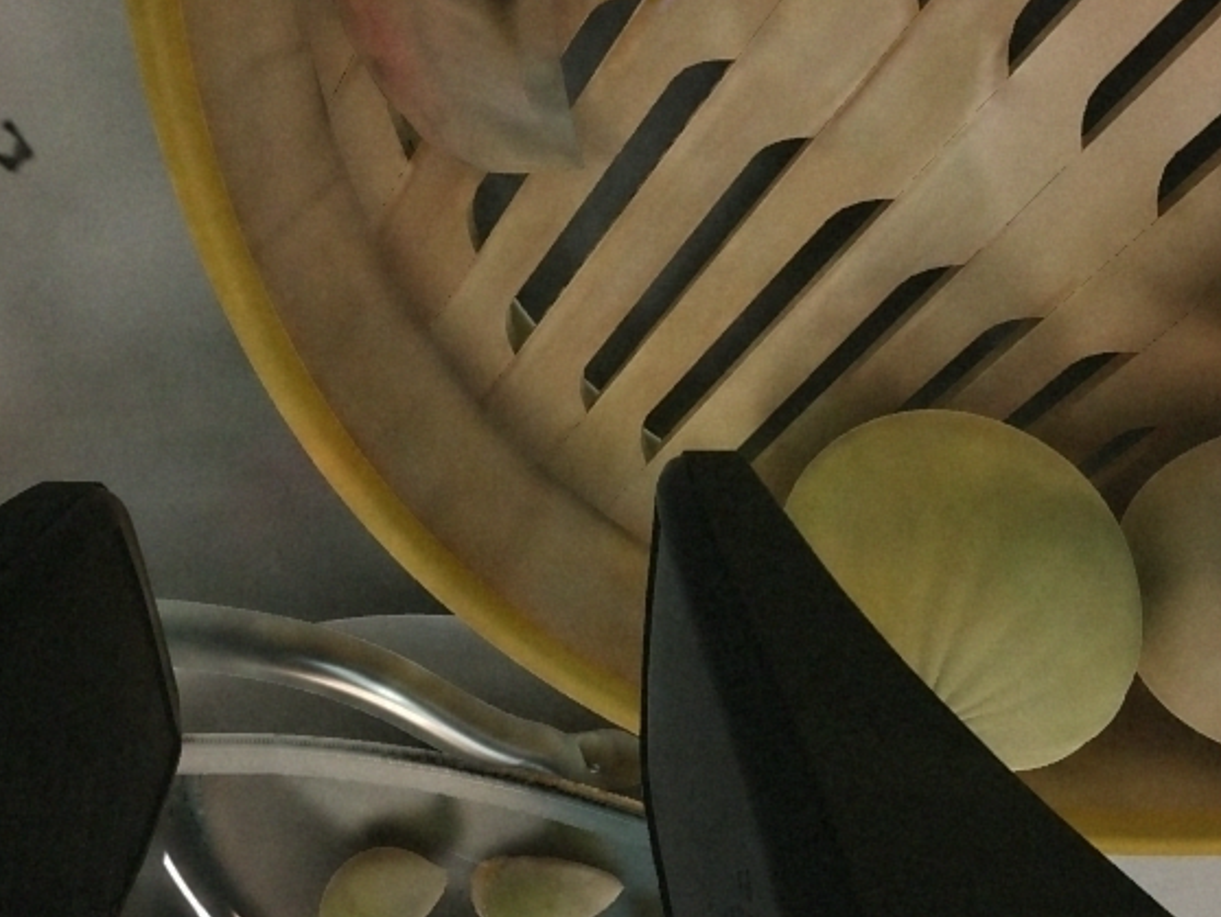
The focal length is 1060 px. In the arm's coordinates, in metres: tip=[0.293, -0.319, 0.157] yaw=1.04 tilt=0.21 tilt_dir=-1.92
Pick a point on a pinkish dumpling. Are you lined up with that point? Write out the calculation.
Pinkish dumpling: pixel (458, 14)
Where the gripper would land: (638, 129)
Offset right in the picture ≈ -0.018 m
Offset up in the picture ≈ 0.024 m
Picture right, in the arm's axes = (cos(yaw), sin(yaw)) = (cos(1.04), sin(1.04)) = (0.506, 0.862)
Picture up, in the arm's axes = (-sin(yaw), cos(yaw)) = (-0.862, 0.506)
Move = offset right · picture right + offset up · picture up = -0.018 · (0.506, 0.862) + 0.024 · (-0.862, 0.506) = (-0.030, -0.003) m
New position = tip + move = (0.293, -0.319) + (-0.030, -0.003) = (0.263, -0.322) m
Length of the move = √((-0.030)² + (-0.003)²) = 0.030 m
Lined up (within 0.02 m)? 0.030 ≥ 0.02, so no
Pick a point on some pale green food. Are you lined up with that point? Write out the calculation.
Pale green food: pixel (359, 902)
Where the gripper would land: (638, 129)
Offset right in the picture ≈ -0.066 m
Offset up in the picture ≈ -0.212 m
Picture right, in the arm's axes = (cos(yaw), sin(yaw)) = (cos(1.04), sin(1.04)) = (0.506, 0.862)
Picture up, in the arm's axes = (-sin(yaw), cos(yaw)) = (-0.862, 0.506)
Move = offset right · picture right + offset up · picture up = -0.066 · (0.506, 0.862) + (-0.212) · (-0.862, 0.506) = (0.149, -0.164) m
New position = tip + move = (0.293, -0.319) + (0.149, -0.164) = (0.442, -0.483) m
Length of the move = √(0.149² + (-0.164)²) = 0.222 m
Lined up (within 0.02 m)? 0.222 ≥ 0.02, so no
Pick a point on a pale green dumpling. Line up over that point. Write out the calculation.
Pale green dumpling: pixel (517, 898)
Where the gripper would land: (638, 129)
Offset right in the picture ≈ -0.022 m
Offset up in the picture ≈ -0.202 m
Picture right, in the arm's axes = (cos(yaw), sin(yaw)) = (cos(1.04), sin(1.04)) = (0.506, 0.862)
Picture up, in the arm's axes = (-sin(yaw), cos(yaw)) = (-0.862, 0.506)
Move = offset right · picture right + offset up · picture up = -0.022 · (0.506, 0.862) + (-0.202) · (-0.862, 0.506) = (0.163, -0.121) m
New position = tip + move = (0.293, -0.319) + (0.163, -0.121) = (0.456, -0.440) m
Length of the move = √(0.163² + (-0.121)²) = 0.203 m
Lined up before the move (within 0.02 m)? 0.203 ≥ 0.02, so no
